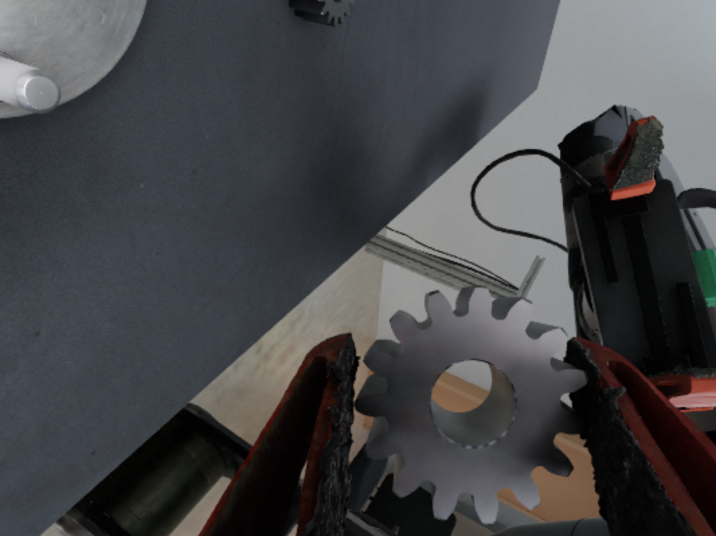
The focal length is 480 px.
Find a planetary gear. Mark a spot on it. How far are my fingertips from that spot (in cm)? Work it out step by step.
Where the fingertips would meet: at (460, 363), depth ≈ 10.2 cm
Planetary gear: at (525, 390), depth ≈ 8.5 cm
Ahead = object depth − fingertip depth = 8.5 − 10.2 = -1.7 cm
Right of the fingertips ≈ 1.0 cm
Down from the fingertips ≈ 0.1 cm
Straight-line distance = √(ahead² + right² + down²) = √((-1.7)² + 1.0² + 0.1²) = 2.0 cm
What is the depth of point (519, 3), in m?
0.736
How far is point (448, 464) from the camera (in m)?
0.085
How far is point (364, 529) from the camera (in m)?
0.567
